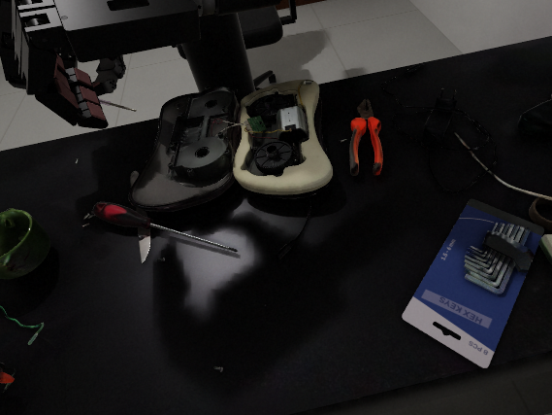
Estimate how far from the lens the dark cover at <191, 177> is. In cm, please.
Around 62.5 centimetres.
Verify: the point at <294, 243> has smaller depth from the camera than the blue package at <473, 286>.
No.
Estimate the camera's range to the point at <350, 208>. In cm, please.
Around 57.0 centimetres.
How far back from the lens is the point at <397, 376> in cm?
Around 41.4 centimetres.
